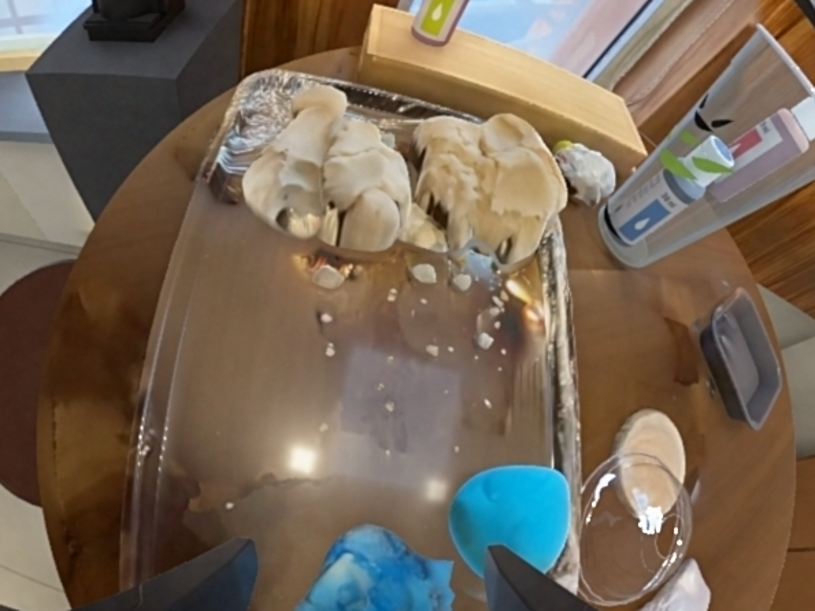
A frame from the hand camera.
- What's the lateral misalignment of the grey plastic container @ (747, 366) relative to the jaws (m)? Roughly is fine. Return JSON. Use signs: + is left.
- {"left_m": -0.32}
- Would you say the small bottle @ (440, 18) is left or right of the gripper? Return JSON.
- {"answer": "right"}
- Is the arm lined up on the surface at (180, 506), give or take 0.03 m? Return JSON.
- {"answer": false}
